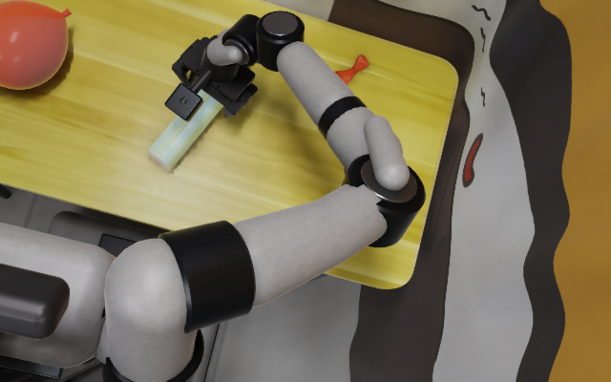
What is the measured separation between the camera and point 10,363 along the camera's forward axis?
2.041 ft

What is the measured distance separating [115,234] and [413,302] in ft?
2.56

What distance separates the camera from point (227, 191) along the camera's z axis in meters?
1.01

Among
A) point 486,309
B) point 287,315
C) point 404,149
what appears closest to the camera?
point 486,309

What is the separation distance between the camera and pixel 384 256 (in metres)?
1.03

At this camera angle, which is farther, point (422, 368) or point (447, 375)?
point (422, 368)

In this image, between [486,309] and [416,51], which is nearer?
[486,309]

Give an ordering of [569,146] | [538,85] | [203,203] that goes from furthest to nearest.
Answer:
[203,203] > [538,85] > [569,146]

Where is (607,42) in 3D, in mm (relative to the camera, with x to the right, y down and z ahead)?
(321, -158, 630)

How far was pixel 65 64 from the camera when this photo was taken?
1001mm

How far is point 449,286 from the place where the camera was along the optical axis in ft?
3.24

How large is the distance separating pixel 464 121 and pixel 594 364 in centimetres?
58.0

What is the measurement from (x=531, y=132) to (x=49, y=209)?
1350mm

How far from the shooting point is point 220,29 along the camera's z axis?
1062 millimetres

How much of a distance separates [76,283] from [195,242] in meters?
0.13

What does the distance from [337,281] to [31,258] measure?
128.4cm

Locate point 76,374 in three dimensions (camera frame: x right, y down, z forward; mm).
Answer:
(-319, 257, 828)

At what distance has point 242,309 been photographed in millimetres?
509

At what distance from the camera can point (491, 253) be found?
0.84 meters

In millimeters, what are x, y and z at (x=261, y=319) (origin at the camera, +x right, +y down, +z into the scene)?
(-127, 368, 1699)

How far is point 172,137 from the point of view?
3.146ft

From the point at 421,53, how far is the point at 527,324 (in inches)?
22.96

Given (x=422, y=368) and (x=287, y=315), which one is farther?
(x=287, y=315)
